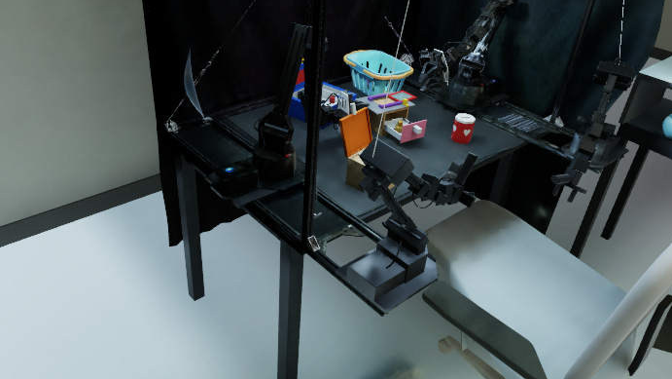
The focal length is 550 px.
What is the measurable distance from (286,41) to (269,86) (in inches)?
6.94

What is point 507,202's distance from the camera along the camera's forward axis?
96.95 inches

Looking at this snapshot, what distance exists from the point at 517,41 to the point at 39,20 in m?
1.87

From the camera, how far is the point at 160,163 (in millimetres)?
1920

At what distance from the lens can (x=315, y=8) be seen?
41.80 inches

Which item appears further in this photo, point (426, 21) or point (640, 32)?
point (426, 21)

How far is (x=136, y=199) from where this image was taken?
2.80 m

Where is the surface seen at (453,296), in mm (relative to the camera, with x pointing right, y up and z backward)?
(299, -272, -1407)

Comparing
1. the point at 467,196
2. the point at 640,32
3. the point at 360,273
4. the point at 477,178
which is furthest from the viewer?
the point at 477,178

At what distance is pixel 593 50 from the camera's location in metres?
1.93

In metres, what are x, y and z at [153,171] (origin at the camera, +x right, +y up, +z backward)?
(-0.937, 0.090, -2.802)

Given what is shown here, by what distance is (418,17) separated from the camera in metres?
2.42

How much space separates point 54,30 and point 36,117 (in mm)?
373

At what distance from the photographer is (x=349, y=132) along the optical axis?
162.0 centimetres

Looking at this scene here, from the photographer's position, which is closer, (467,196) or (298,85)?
(467,196)

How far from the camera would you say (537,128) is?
208.8 centimetres

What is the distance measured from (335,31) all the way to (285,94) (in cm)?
71.6
